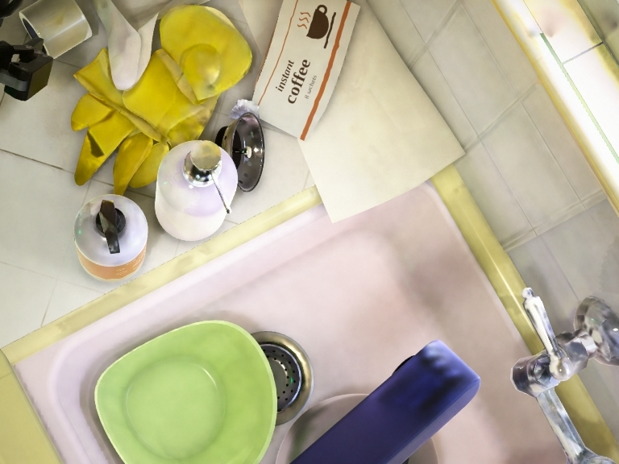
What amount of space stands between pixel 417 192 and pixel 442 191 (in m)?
0.03

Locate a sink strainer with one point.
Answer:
[237, 154]

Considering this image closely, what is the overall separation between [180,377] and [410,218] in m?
0.33

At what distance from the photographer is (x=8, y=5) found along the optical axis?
775 mm

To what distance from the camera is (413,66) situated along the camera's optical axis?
43.45 inches

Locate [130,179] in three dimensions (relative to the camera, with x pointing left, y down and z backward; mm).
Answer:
(178, -53, -1026)

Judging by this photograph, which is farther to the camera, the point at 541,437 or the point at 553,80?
the point at 541,437

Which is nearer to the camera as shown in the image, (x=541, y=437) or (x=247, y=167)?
(x=247, y=167)

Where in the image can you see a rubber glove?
(193, 47)

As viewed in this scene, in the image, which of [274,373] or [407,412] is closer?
[407,412]

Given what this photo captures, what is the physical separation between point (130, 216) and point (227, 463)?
367 mm

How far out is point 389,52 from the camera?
1.12 meters

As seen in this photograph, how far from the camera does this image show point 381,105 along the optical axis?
111.5 cm

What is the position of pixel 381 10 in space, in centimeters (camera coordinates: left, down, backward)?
(-7.8, -23.9, -110.6)

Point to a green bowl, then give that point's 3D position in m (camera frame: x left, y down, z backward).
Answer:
(169, 391), at (0.163, 0.187, -1.200)

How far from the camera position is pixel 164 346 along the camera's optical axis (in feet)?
3.86

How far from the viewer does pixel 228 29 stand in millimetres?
1069

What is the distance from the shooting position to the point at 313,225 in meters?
1.13

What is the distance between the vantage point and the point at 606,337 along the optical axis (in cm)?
96.0

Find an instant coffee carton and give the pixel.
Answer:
[301,94]

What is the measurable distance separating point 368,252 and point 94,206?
44.6cm
